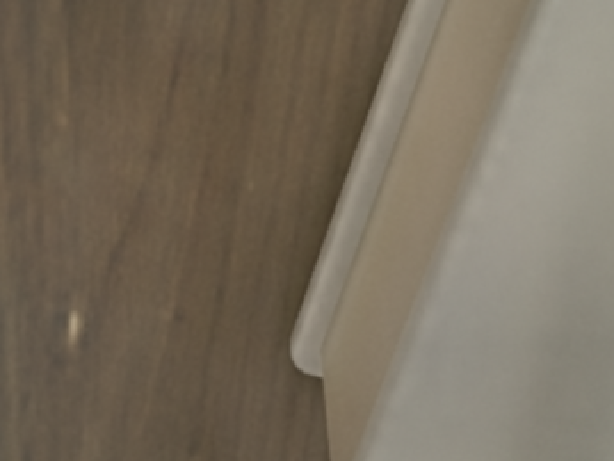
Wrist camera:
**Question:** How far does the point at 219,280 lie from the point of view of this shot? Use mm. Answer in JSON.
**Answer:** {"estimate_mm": 363}

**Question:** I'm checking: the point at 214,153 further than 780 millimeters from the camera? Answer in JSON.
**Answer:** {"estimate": false}

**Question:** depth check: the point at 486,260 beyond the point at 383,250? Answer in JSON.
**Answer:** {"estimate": false}

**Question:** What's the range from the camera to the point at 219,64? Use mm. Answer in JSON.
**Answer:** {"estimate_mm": 339}

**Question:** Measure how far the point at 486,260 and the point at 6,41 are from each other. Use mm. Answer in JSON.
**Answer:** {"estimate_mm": 148}

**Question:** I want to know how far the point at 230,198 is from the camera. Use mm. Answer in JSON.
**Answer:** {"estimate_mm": 353}

